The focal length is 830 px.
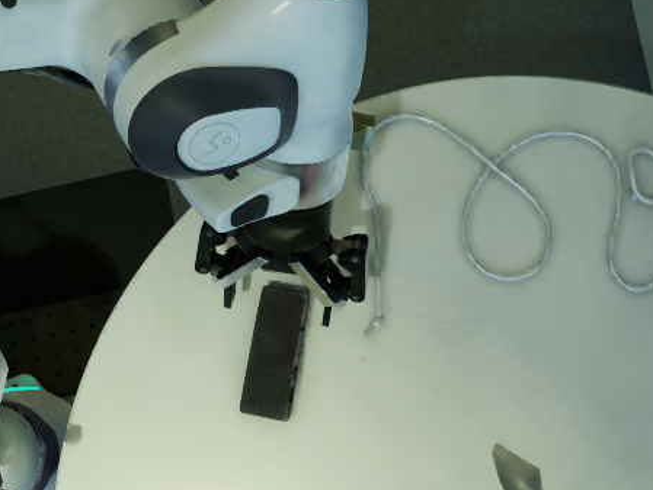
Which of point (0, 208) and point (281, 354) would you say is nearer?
point (281, 354)

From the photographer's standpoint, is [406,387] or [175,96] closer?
[175,96]

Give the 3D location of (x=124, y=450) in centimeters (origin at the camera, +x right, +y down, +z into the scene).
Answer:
(-19.9, 20.2, 80.8)

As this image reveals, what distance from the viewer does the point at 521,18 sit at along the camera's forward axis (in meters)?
2.091

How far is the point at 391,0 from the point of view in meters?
2.104

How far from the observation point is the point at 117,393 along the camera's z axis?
82.0 cm

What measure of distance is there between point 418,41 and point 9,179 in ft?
3.497

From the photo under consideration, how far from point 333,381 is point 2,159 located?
58.68 inches

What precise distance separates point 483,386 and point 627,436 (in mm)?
139

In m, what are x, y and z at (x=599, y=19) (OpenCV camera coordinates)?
(0.658, -0.546, 2.088)

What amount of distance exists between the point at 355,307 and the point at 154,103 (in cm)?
40.0

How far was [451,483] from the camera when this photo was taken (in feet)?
2.638

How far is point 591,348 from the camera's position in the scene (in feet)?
2.731

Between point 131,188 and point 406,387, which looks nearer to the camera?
point 406,387

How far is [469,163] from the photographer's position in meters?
0.872

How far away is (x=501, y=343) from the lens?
0.833 metres

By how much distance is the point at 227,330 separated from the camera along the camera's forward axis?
0.834 meters
